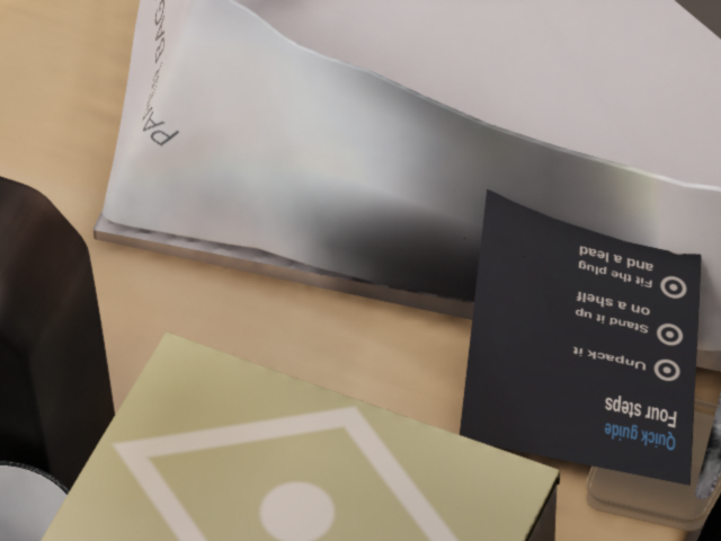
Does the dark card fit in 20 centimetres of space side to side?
Yes
